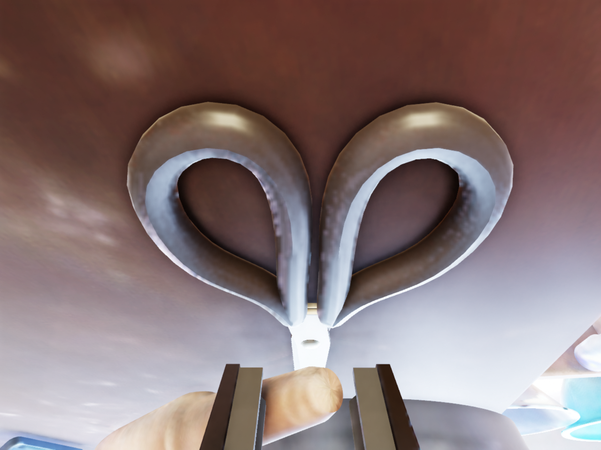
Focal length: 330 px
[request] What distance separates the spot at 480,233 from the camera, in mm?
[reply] That's 66 millimetres.
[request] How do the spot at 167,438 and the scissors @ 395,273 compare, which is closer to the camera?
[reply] That's the scissors @ 395,273.
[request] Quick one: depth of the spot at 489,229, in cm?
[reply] About 6.6 centimetres from the camera.
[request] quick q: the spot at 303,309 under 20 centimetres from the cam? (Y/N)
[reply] Y
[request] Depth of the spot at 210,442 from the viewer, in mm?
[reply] Approximately 85 millimetres.
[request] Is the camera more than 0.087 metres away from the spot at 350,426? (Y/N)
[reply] Y
